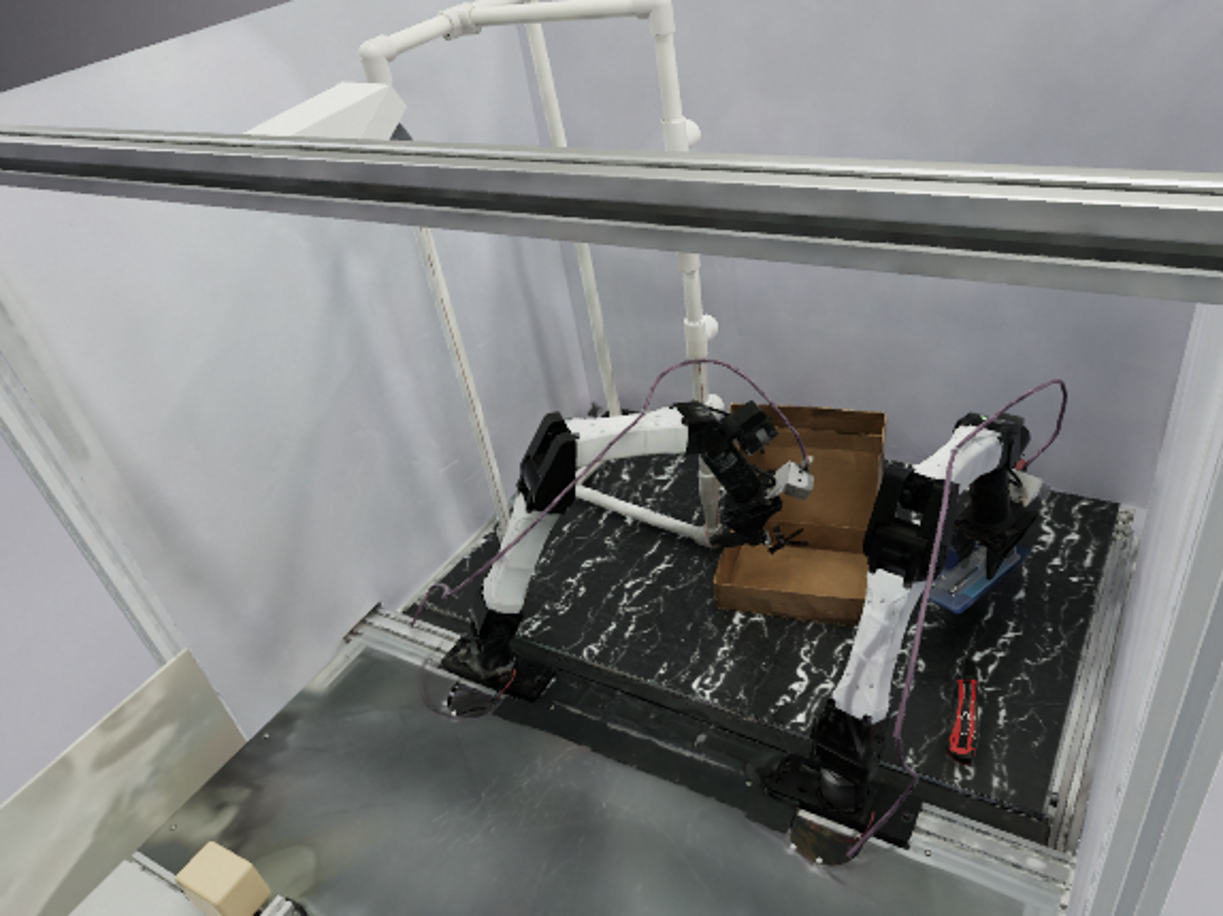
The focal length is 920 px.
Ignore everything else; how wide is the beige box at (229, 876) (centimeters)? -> Around 11 cm
